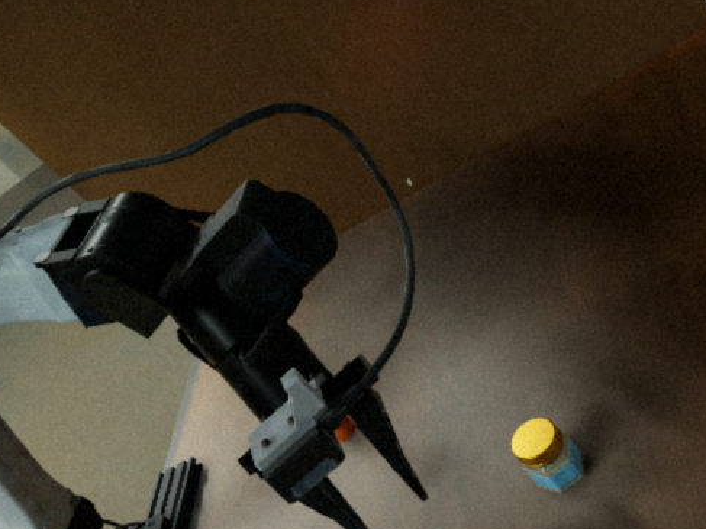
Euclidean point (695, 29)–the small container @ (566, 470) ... 24.2 inches
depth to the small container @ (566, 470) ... 27.7 inches
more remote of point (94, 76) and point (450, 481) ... point (94, 76)
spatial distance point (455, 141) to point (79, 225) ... 26.9 inches
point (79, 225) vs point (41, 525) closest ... point (79, 225)
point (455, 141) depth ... 46.0 inches
